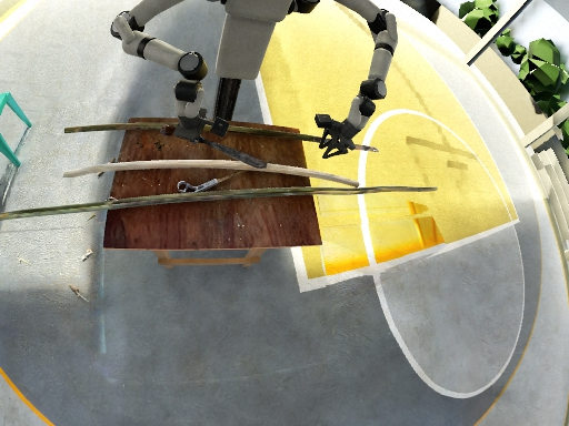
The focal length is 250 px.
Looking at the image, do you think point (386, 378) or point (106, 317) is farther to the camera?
point (386, 378)

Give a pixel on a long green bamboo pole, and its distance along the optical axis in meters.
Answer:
(327, 190), 0.867 meters

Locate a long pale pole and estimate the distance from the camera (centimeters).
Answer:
(163,165), 70.1 centimeters

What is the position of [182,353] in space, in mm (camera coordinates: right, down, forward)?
(-537, 742, 1070)

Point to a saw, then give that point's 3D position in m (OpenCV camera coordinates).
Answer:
(205, 185), at (-0.248, -0.085, 0.734)

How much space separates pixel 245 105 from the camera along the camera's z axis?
6.155 feet

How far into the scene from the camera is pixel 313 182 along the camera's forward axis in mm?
1784

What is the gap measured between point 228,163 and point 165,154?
0.225m

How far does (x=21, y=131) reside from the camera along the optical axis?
42.96 inches

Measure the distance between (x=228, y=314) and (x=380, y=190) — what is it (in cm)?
100.2

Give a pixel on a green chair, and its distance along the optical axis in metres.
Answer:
(23,118), 1.023 metres

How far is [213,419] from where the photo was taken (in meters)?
0.957

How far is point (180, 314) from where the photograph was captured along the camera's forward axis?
45.36 inches

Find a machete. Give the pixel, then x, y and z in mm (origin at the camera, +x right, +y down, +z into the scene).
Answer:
(233, 152), at (-159, -191, 746)

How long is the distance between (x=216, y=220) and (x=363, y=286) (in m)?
1.246

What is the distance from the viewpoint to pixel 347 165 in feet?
6.479

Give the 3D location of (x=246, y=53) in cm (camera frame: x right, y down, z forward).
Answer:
(-13.7, -56.9, 74.0)

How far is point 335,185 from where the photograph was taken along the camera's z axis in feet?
6.038

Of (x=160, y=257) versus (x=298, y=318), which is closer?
(x=160, y=257)

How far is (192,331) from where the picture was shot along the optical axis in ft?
3.735

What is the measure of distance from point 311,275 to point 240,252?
18.28 inches

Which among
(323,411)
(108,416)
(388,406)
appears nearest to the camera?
(108,416)
